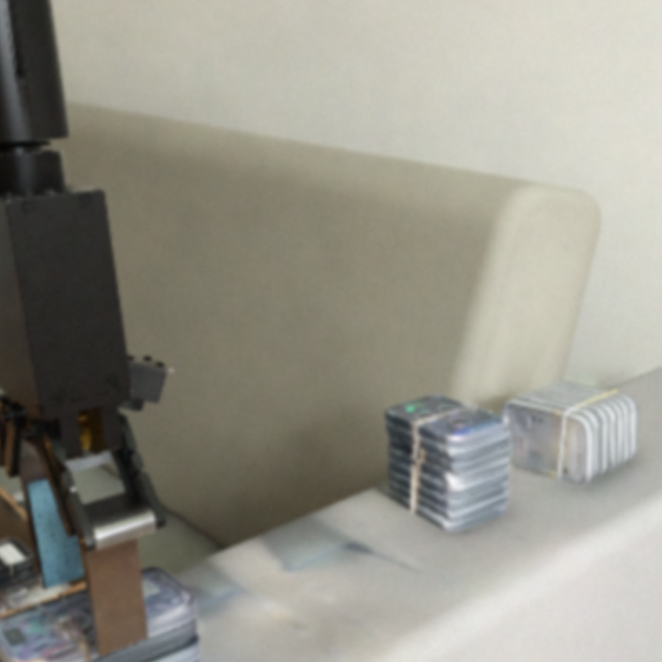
I'm trying to figure out if pixel [534, 169] or pixel [310, 357] is closer to the camera. Which?
a: pixel [534, 169]
b: pixel [310, 357]
-> b: pixel [310, 357]
Does pixel [593, 618] appear closer to the camera than pixel [627, 304] in this picture?
a: Yes
b: No
-> a: Yes
From where the camera stands, is pixel [635, 110] or pixel [475, 157] closer?
a: pixel [475, 157]
b: pixel [635, 110]
-> b: pixel [635, 110]
Straight-line distance, pixel [310, 357] to pixel [374, 353]?
a: 0.088 m
b: 0.062 m
c: 0.179 m
d: 0.126 m
-> a: 0.088 m
